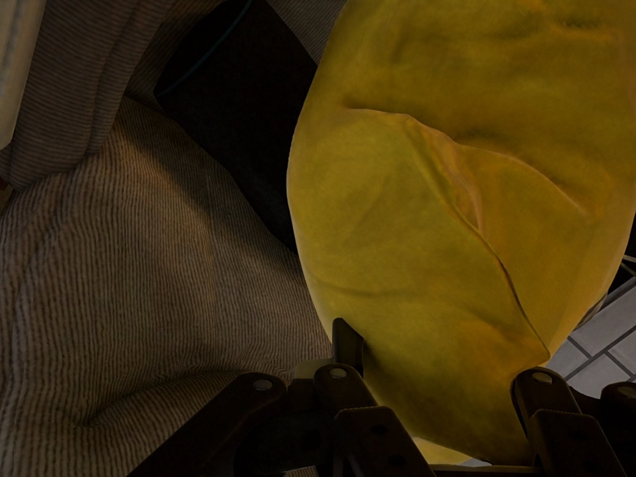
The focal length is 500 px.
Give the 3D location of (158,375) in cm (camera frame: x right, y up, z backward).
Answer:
(-13.5, -11.6, -41.9)

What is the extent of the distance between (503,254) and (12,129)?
17.8 centimetres

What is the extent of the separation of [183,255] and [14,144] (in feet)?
0.57

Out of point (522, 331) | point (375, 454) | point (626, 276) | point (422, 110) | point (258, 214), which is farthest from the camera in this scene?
point (626, 276)

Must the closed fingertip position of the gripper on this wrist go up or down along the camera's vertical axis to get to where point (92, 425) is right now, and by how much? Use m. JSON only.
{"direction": "down", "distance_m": 0.093}

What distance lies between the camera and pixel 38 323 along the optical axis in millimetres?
328

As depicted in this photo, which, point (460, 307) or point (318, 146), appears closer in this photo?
point (460, 307)

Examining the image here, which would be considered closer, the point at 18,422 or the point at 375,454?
the point at 375,454

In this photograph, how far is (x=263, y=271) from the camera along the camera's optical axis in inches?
23.04

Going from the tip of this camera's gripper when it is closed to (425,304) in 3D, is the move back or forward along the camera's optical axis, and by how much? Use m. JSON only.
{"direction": "back", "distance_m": 0.043}

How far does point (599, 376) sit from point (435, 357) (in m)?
1.08

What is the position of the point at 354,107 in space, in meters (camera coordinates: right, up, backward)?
(0.016, 0.057, -0.215)

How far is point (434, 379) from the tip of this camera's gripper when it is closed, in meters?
0.05

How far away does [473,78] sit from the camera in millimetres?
203

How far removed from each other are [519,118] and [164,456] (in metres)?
0.21

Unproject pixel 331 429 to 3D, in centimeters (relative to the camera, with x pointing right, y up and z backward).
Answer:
(0.3, -4.0, -10.4)

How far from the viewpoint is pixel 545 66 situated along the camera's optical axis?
20.1cm

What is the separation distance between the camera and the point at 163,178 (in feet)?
1.70

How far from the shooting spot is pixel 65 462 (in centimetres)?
28.5

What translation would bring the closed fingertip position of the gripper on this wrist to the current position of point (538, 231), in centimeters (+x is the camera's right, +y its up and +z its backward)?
(6.5, 3.9, -4.3)

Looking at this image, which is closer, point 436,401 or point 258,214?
point 436,401

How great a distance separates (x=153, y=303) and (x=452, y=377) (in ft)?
1.21

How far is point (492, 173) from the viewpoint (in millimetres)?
190

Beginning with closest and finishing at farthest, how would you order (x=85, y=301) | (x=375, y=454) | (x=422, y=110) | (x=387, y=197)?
(x=375, y=454) < (x=387, y=197) < (x=422, y=110) < (x=85, y=301)

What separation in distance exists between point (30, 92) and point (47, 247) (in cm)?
11.8

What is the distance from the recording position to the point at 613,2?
21.8 centimetres

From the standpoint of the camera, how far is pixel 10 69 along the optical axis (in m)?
0.14
